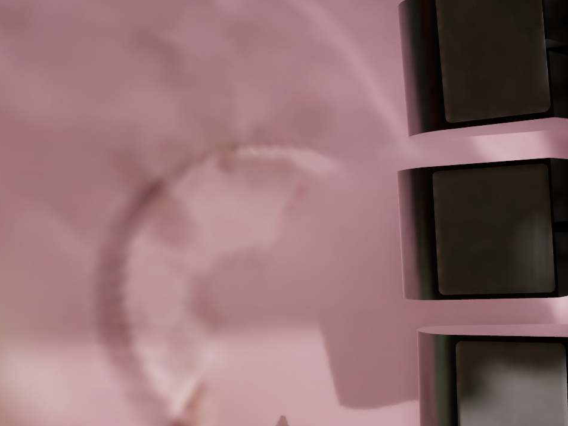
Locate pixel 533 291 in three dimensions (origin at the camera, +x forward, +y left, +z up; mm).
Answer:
(132, -50, -16)

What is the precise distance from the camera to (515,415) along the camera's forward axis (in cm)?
12.8

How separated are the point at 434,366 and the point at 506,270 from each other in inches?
0.98

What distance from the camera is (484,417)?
0.130m

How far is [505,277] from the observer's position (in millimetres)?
134

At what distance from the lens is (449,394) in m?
0.135

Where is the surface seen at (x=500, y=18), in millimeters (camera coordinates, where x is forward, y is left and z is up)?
(129, -42, 38)

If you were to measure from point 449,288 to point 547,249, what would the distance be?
2.1cm

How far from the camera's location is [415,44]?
0.137 metres

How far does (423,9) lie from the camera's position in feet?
0.445

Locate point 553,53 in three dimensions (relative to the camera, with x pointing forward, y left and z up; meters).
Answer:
(0.130, -0.053, 0.031)

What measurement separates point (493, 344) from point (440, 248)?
0.022 m

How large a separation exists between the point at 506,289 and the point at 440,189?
0.024 meters

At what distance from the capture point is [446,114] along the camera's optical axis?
132 mm

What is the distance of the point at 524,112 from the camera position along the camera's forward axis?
0.128 meters

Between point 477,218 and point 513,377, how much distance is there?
0.032 m

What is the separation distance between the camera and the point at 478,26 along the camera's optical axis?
130mm
